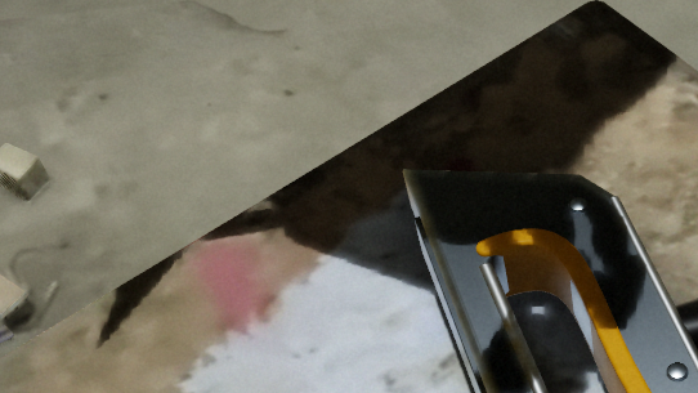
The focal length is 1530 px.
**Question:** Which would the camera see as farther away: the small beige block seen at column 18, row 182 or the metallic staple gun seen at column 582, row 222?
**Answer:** the small beige block

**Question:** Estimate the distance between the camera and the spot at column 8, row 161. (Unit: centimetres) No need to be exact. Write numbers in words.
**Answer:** one hundred sixteen centimetres

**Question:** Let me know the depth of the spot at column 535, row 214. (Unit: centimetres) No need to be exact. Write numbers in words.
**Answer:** forty centimetres

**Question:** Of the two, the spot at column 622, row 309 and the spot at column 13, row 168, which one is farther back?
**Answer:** the spot at column 13, row 168

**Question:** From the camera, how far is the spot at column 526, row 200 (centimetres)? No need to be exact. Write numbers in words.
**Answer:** forty-one centimetres

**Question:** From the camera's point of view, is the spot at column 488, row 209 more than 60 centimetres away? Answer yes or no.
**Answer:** no

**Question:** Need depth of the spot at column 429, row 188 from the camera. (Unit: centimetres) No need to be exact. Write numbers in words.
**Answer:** forty-two centimetres

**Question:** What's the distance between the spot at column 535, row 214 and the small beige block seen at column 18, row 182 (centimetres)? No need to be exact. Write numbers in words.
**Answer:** eighty centimetres

